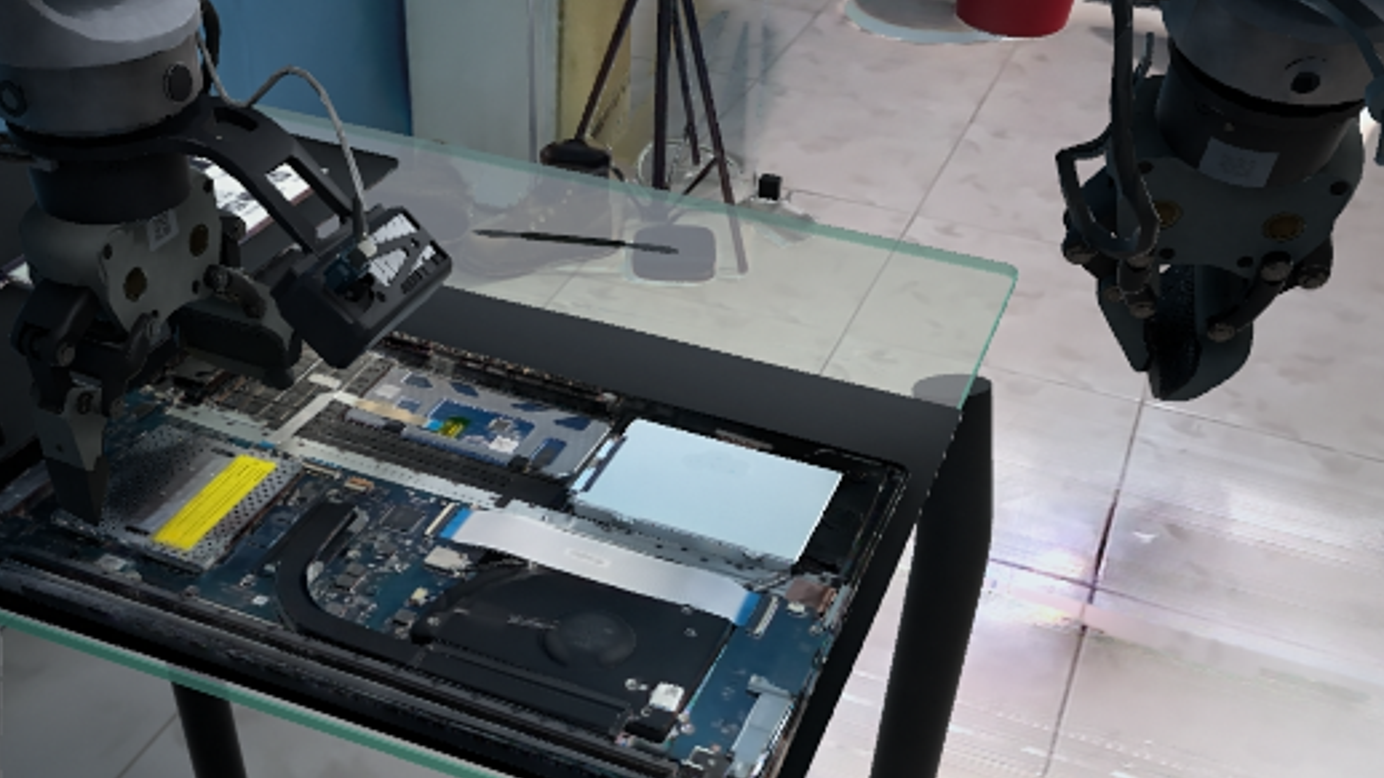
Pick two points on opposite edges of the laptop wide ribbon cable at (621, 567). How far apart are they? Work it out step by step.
Physical size: about 14.1 cm
Edges: (454, 518), (755, 607)
Apparent size = sqrt((755 - 454)^2 + (607 - 518)^2) = 314 px
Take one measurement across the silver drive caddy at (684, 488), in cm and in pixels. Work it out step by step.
Physical size: about 11.0 cm
Edges: (590, 464), (817, 524)
Apparent size = sqrt((817 - 590)^2 + (524 - 464)^2) = 235 px
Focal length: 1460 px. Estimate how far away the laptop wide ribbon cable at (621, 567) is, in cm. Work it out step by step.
Depth = focal length * physical size / apparent size = 1460 * 14.1 / 314 = 65.6 cm
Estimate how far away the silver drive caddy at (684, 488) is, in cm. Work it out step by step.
Depth = focal length * physical size / apparent size = 1460 * 11.0 / 235 = 68.3 cm
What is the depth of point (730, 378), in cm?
76.6
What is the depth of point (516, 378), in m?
0.728
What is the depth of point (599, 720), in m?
0.550
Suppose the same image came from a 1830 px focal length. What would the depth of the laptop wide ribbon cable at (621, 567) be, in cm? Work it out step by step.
Depth = focal length * physical size / apparent size = 1830 * 14.1 / 314 = 82.2 cm
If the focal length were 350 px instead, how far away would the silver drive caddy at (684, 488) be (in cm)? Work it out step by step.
Depth = focal length * physical size / apparent size = 350 * 11.0 / 235 = 16.4 cm
